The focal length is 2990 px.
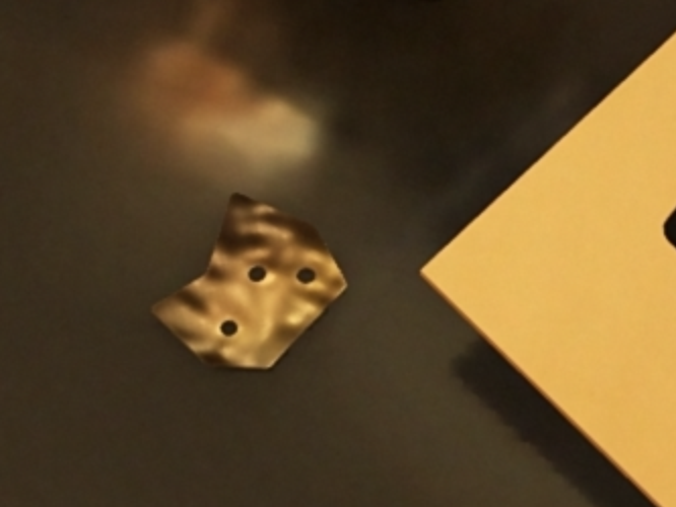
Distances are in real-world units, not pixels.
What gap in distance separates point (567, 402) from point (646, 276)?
48 mm

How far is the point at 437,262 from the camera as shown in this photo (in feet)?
2.900

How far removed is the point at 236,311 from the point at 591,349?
12.2cm

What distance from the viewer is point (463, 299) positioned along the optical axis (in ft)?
2.887

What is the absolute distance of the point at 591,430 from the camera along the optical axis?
2.846 feet

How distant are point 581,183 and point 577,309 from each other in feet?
0.134

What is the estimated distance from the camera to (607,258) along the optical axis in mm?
889

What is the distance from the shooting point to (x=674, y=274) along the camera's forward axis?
0.889 m

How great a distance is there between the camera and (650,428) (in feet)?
2.852

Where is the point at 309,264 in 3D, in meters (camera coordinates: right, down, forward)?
(-0.009, 0.004, 0.945)

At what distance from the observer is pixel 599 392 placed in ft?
2.862

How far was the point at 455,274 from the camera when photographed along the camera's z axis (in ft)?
2.896

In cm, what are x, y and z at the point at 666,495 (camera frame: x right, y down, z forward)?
(9.4, 7.0, 86.2)

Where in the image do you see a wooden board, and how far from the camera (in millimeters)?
(557, 307), 882 millimeters
